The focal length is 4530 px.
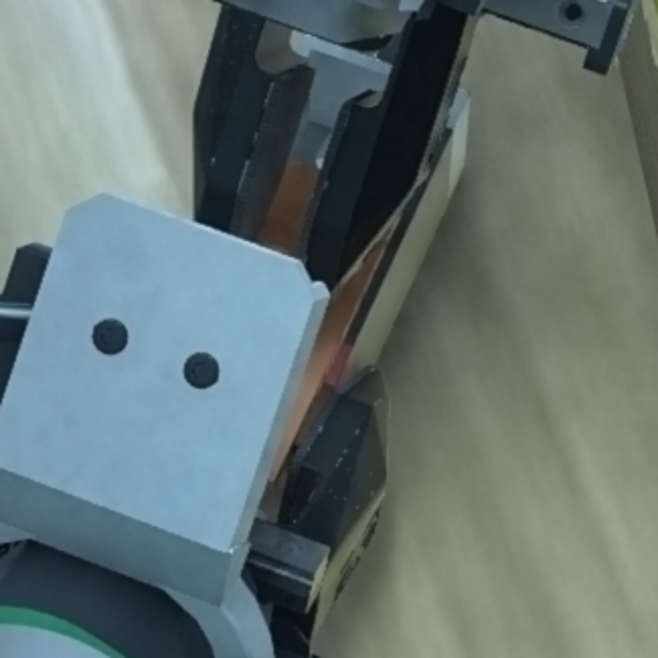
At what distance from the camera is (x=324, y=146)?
0.97 meters

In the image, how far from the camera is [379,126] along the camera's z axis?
0.88 meters

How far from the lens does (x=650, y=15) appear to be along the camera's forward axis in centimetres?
95.1

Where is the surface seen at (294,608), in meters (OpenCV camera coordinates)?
(-0.007, 0.054, 0.869)

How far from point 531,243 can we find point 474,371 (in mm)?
34

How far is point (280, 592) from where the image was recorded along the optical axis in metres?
0.87

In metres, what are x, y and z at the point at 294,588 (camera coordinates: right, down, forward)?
(-0.007, 0.050, 0.866)

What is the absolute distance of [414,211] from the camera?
936 millimetres

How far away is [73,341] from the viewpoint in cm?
82.6

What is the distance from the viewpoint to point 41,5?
1.00 m

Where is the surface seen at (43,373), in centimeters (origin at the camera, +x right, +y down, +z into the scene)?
(-5.2, 0.8, 82.7)

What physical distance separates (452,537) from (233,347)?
0.13 m

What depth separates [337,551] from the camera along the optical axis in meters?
0.88

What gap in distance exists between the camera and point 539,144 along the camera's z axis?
3.222 feet
